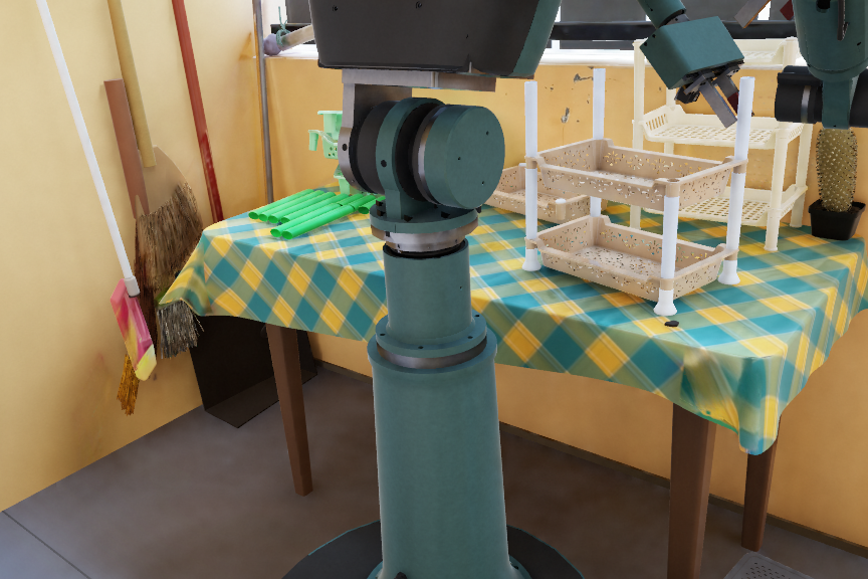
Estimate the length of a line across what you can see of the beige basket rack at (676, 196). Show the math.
True size ≈ 30.9 cm
Opposite edges: (526, 218), (739, 234)
Size in the image = √((739 − 526)² + (234 − 218)²) = 214 px
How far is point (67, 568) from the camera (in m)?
1.673
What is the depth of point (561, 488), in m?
1.803
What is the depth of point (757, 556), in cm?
124.7
